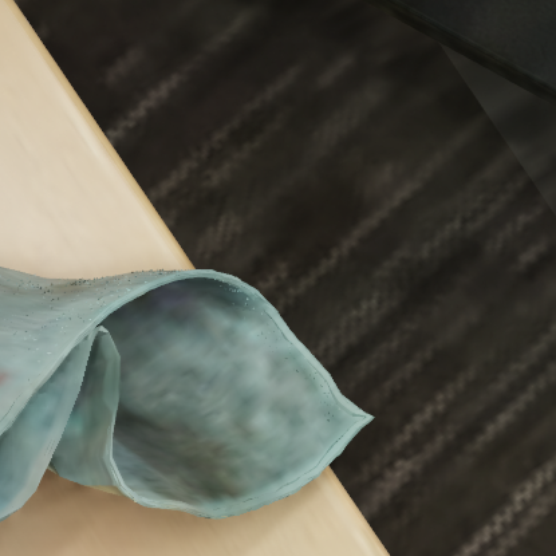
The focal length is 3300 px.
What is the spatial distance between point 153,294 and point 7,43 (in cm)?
12.2

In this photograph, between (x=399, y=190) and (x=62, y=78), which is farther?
(x=399, y=190)

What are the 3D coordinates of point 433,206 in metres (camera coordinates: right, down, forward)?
(0.112, -0.051, 2.370)

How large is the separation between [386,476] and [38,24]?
41.3 centimetres

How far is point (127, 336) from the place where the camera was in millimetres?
1309

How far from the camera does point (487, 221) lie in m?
2.371

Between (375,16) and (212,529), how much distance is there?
3.777 feet

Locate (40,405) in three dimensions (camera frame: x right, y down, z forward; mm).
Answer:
(-88, 47, 1223)

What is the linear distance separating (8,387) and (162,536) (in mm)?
110

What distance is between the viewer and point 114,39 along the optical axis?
2.386m

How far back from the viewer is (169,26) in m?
2.392

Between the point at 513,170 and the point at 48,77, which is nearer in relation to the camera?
the point at 48,77

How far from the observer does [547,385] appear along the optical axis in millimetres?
2340

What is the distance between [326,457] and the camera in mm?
1297

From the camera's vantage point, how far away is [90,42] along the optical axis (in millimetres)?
2384

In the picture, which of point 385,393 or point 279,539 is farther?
point 385,393

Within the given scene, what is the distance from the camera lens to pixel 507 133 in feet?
7.843
